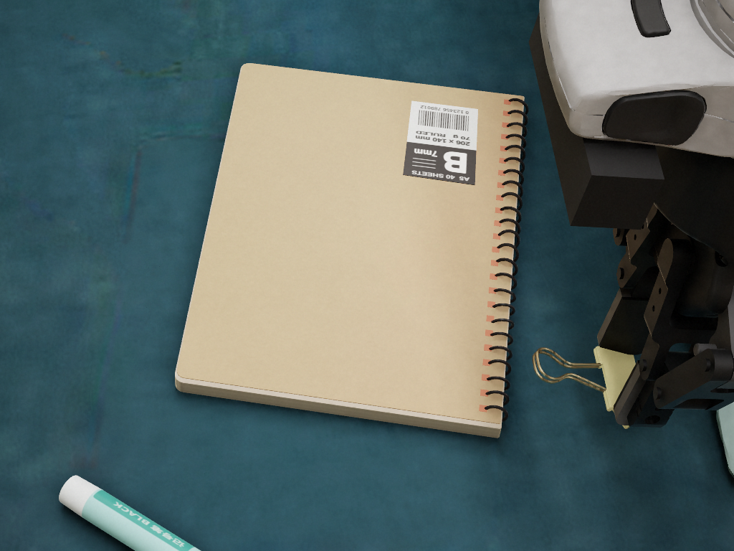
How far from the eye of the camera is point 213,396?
2.362ft

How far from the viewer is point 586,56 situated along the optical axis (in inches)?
20.44

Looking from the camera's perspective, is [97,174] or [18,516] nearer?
[18,516]

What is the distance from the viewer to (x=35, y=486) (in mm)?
687

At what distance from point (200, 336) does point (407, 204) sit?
0.422 feet

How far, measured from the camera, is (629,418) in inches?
26.39

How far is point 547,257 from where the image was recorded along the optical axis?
30.94 inches

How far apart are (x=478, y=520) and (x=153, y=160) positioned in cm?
25.6

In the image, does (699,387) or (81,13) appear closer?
(699,387)

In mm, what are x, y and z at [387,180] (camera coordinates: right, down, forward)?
(10, -47, 799)

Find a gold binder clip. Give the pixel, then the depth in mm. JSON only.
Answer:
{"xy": [614, 378], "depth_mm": 690}

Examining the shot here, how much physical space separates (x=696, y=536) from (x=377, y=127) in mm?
267

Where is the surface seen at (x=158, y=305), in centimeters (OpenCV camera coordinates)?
(-9.8, 1.4, 75.2)

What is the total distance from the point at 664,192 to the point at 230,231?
26.3cm

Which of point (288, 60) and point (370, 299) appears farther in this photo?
point (288, 60)

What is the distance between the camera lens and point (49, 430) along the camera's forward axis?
0.705 metres

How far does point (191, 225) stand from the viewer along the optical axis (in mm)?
785

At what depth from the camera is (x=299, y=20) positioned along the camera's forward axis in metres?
0.883

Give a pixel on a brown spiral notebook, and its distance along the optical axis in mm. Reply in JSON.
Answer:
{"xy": [417, 278], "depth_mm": 761}
